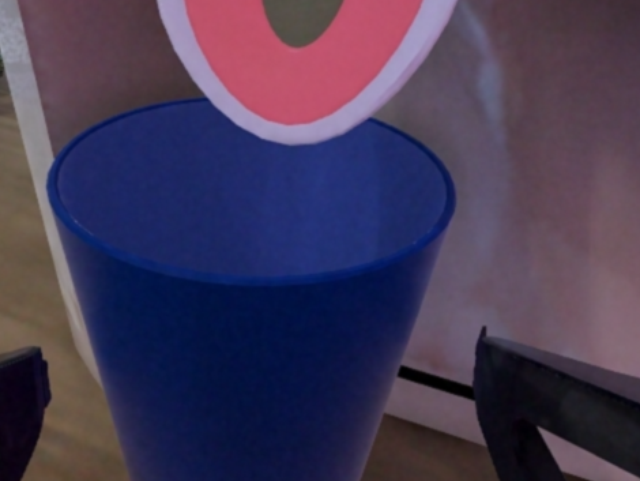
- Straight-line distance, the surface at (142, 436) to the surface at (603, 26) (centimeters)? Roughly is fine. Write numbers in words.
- Twelve centimetres
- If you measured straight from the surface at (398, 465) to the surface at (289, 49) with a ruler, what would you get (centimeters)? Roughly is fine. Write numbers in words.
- Fourteen centimetres
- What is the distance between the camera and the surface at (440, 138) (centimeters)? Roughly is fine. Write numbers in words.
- Thirteen centimetres
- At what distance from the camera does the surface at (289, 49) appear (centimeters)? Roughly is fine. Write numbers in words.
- Eight centimetres
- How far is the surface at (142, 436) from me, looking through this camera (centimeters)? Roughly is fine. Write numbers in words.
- Ten centimetres
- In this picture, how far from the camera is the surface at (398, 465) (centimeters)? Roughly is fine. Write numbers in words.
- Eighteen centimetres
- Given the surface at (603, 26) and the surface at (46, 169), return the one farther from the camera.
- The surface at (46, 169)
